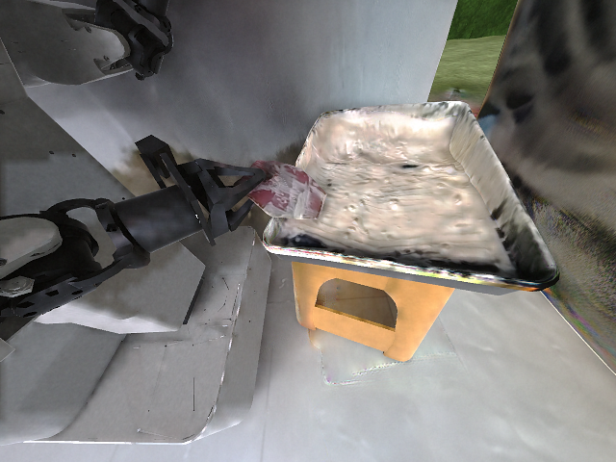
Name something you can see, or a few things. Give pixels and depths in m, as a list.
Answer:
- marbled pink slab [278, 191]: 0.255 m
- rectangular tray [512, 227]: 0.189 m

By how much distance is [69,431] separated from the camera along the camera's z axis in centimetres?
33.4

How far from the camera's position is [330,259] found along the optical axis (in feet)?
0.63

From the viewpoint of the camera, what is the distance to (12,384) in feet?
0.93

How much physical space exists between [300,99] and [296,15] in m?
0.13

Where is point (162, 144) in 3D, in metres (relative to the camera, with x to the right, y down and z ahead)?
(-0.176, -0.104, 0.218)

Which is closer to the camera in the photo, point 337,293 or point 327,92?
point 327,92

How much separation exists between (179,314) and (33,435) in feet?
0.85

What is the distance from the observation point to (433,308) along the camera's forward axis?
305mm

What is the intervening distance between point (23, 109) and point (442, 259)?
503 millimetres

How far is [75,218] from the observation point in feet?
0.80

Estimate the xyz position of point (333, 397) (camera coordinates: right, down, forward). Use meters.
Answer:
(0.069, 0.452, 0.492)

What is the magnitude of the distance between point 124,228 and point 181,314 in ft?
1.07

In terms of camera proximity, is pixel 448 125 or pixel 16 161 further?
pixel 448 125

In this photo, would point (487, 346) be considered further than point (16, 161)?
Yes

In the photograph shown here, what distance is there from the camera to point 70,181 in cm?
24.3

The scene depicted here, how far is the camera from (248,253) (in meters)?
0.55

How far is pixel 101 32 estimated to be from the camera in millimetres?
252
